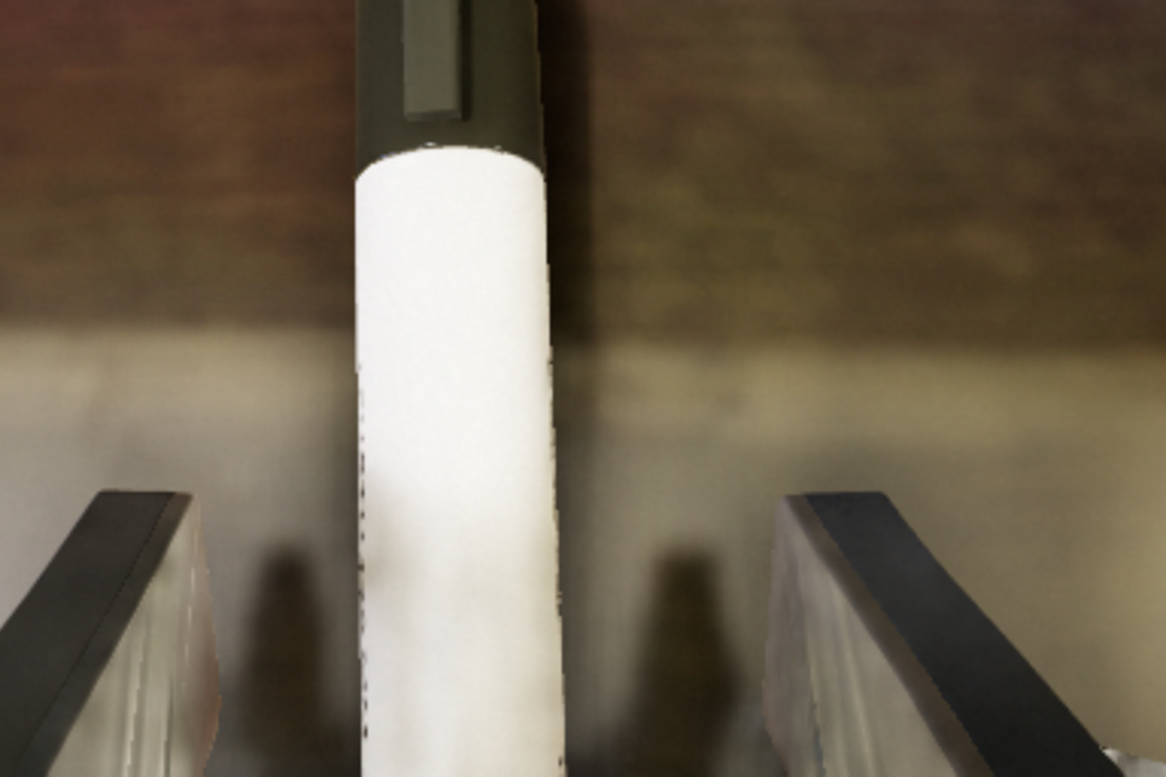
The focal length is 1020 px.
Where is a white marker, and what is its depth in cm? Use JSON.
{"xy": [475, 717], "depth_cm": 8.0}
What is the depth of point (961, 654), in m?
0.06
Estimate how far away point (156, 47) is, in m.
0.12
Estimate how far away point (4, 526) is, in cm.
10.1
